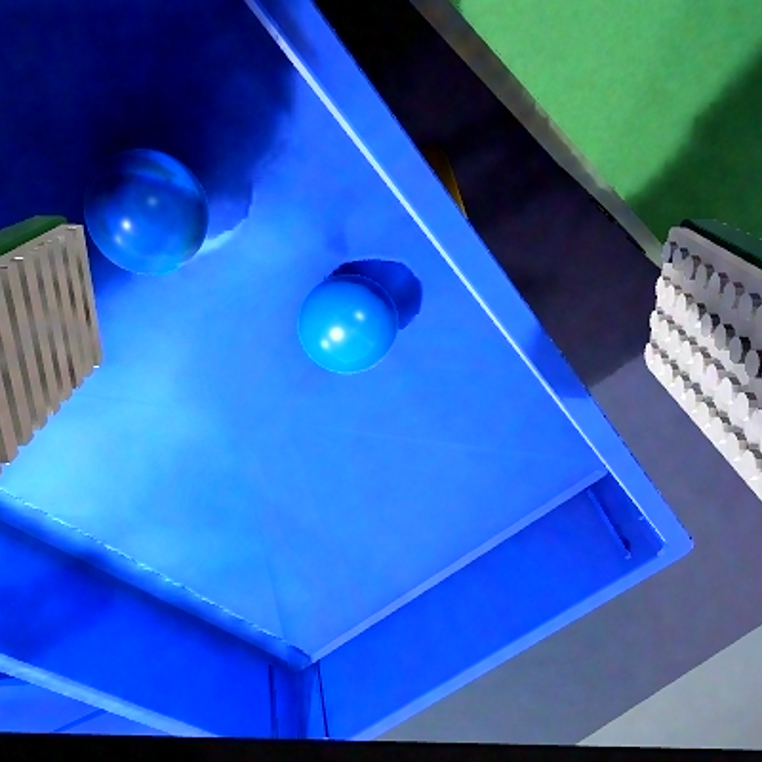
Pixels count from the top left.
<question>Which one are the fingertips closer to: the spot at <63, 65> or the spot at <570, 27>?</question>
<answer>Pretty sure it's the spot at <63, 65>.</answer>
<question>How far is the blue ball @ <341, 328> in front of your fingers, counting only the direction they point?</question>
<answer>Approximately 28.4cm.</answer>
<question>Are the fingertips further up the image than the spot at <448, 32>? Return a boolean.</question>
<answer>False.</answer>
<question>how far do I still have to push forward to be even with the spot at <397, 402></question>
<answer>The spot at <397, 402>: 37.5cm.</answer>
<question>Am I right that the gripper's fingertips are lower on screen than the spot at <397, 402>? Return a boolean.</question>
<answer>False.</answer>
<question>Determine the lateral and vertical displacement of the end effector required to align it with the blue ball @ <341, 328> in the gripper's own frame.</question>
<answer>It's 2.1cm to the left and 11.4cm down.</answer>
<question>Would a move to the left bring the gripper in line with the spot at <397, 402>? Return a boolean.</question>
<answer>False</answer>
